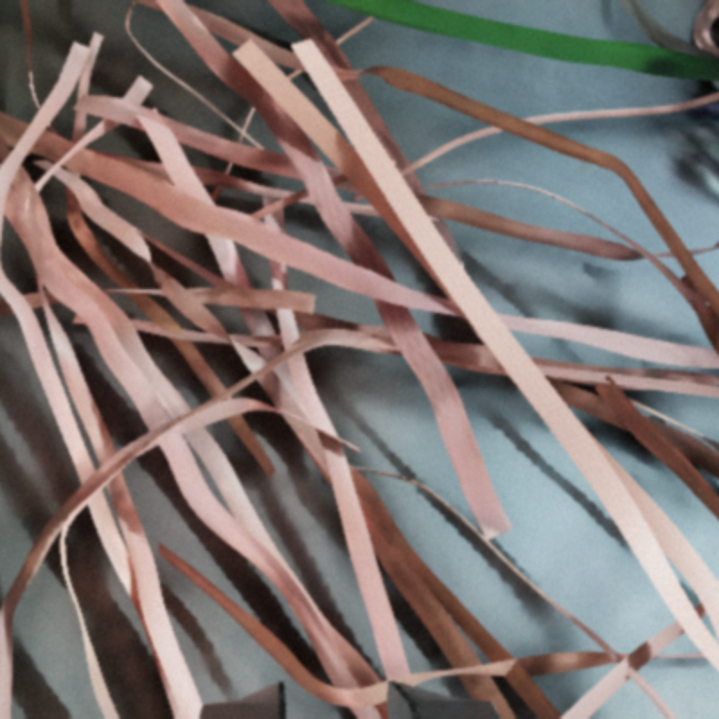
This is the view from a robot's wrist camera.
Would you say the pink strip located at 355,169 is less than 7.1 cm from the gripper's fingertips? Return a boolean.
false
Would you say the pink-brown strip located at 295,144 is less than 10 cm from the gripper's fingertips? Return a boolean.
false
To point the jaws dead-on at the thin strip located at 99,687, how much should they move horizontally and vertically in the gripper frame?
left by 5.2 cm, down by 1.7 cm
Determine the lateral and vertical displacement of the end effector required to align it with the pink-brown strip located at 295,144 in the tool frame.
left by 0.5 cm, up by 11.6 cm
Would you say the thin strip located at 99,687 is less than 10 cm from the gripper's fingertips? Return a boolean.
true
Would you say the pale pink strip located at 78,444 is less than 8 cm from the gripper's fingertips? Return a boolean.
false
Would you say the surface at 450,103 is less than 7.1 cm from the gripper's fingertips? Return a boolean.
false
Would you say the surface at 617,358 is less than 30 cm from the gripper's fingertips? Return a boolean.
true
